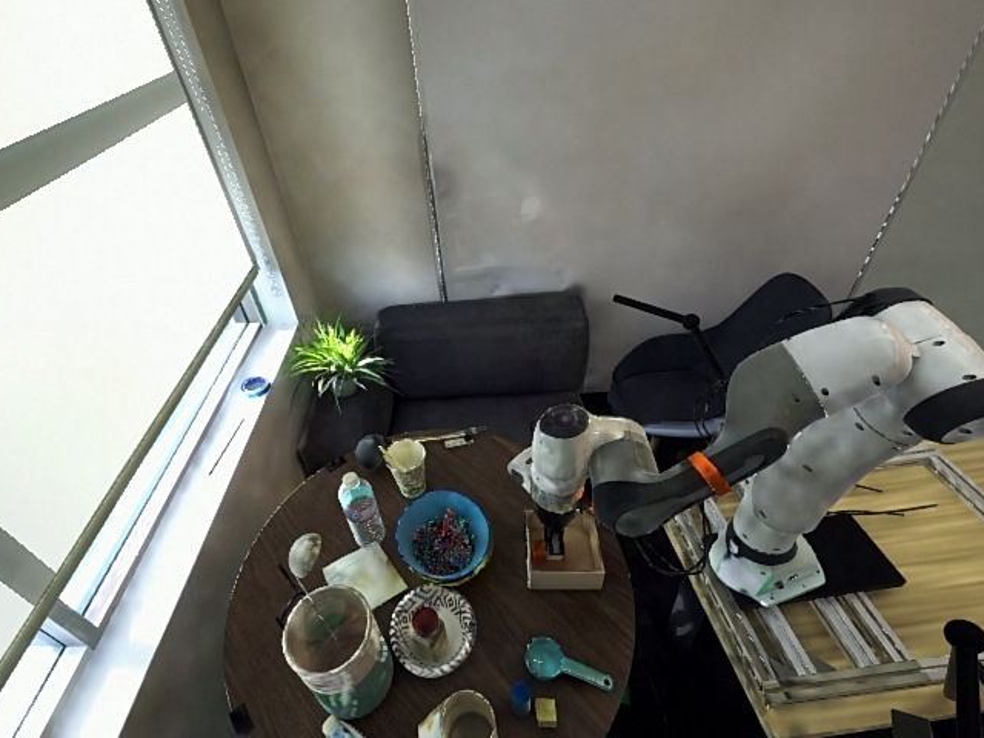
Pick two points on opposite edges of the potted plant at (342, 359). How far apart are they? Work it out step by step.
Physical span ~ 33.9 cm
Opposite edges: (338, 317), (346, 396)
Apparent span = sqrt((346 - 338)**2 + (396 - 317)**2) = 79 px
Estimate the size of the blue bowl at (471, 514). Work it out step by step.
Physical span ~ 17.5 cm
Opposite edges: (397, 535), (490, 535)
Apparent span = 490 - 397 = 93 px
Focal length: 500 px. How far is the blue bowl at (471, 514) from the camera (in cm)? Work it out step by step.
Depth = focal length * physical span / apparent span = 500 * 17.5 / 93 = 94.1 cm
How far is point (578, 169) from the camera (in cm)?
184.9
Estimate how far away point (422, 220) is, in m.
2.002
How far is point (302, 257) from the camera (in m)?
2.126
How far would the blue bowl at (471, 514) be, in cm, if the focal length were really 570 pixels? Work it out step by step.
Depth = focal length * physical span / apparent span = 570 * 17.5 / 93 = 107.3 cm
